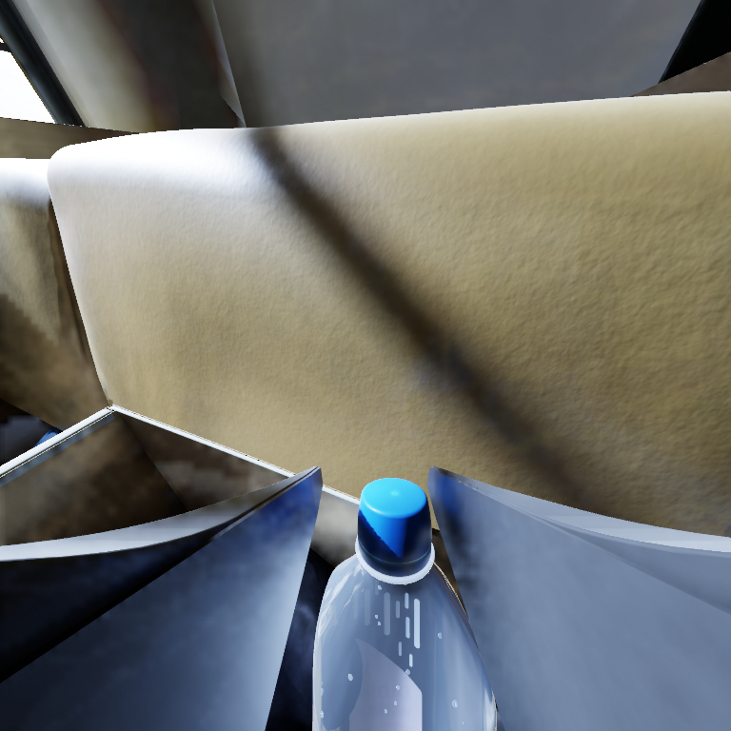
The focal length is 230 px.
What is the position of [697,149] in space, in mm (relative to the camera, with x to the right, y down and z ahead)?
(127, -83, 86)

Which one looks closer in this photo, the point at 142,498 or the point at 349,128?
the point at 349,128

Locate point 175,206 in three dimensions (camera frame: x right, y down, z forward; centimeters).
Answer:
(-13.7, -11.5, 16.3)

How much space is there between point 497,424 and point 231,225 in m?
0.207

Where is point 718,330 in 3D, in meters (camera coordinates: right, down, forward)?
(0.145, -0.014, 0.093)

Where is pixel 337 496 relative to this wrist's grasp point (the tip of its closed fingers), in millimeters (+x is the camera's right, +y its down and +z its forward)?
(-19, 19, 16)

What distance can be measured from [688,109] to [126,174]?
33.0 centimetres

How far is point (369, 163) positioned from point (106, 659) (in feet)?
0.555

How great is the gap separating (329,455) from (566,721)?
14.1 centimetres

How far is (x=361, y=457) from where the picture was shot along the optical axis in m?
0.154

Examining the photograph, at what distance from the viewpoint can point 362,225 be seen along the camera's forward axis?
125mm

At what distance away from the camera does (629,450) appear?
0.359 feet

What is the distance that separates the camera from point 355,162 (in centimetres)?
12.3

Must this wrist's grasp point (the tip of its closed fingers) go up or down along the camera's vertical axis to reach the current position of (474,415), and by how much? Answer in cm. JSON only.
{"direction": "up", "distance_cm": 2.0}

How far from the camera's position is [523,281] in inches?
4.21

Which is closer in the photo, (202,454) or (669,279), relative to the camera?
(669,279)

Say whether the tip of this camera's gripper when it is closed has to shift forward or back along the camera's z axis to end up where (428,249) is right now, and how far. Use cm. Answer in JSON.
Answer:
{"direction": "forward", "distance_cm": 1.8}

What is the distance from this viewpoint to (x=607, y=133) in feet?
0.310

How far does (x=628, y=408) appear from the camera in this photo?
0.106 meters

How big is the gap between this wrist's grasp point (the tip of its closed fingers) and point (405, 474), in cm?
5.7

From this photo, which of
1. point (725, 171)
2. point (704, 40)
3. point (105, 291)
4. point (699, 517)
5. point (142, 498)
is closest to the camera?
point (725, 171)

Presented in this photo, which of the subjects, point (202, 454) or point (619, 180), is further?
point (202, 454)

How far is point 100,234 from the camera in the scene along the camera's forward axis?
0.659ft

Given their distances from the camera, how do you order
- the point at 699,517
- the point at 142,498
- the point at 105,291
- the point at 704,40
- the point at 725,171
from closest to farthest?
the point at 725,171 → the point at 699,517 → the point at 142,498 → the point at 105,291 → the point at 704,40

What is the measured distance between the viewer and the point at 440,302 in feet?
0.390

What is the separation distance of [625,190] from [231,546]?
0.562 ft

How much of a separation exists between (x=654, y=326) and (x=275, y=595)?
0.553 ft
